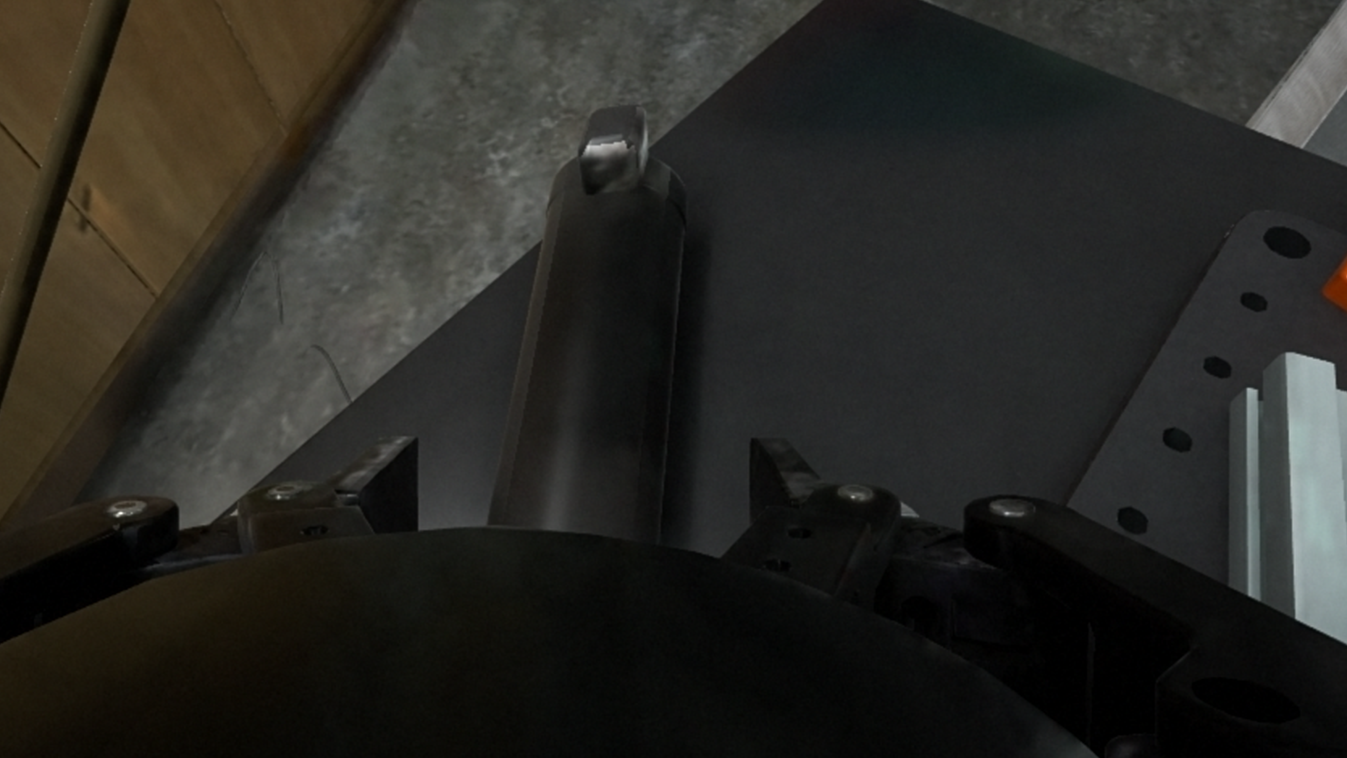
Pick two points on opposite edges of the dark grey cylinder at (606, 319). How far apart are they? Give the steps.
Actual size: about 3.8 cm
Edges: (528, 310), (676, 327)
Size in pixels = sqrt((676 - 528)^2 + (327 - 310)^2) = 149 px
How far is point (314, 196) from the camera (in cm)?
139.2
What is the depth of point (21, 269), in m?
0.120
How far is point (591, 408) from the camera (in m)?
0.185
